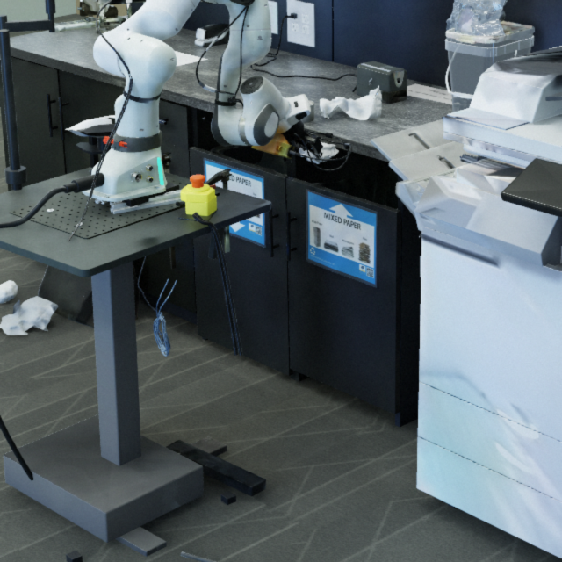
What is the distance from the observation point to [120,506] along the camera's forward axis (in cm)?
374.6

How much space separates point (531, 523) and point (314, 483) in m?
0.679

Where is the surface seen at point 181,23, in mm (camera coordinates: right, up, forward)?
(-250, 648, 3673)

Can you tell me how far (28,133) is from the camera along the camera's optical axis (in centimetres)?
541.0

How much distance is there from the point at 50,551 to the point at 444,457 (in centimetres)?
104.5

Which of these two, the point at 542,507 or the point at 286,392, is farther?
the point at 286,392

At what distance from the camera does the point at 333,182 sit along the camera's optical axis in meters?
4.489

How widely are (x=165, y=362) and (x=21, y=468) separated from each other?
960 mm

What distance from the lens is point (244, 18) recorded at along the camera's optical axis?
378.8cm

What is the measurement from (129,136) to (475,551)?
1.370m

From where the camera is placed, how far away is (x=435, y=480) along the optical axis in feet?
12.648

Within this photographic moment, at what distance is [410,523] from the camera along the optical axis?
151.57 inches

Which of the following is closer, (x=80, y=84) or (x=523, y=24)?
(x=523, y=24)

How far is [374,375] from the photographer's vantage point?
435.2 cm

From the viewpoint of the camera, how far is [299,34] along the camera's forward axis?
509.5 centimetres

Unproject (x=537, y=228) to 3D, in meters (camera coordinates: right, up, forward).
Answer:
(0.596, 0.121, 3.393)

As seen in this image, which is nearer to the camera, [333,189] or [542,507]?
[542,507]
